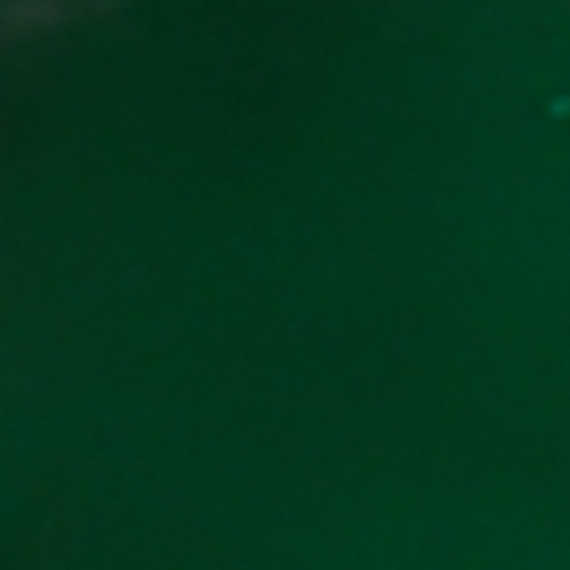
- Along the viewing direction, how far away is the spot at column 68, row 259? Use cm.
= 26.2
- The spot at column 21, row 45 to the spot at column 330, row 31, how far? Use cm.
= 7.5
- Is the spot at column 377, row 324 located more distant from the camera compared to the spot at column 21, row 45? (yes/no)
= no
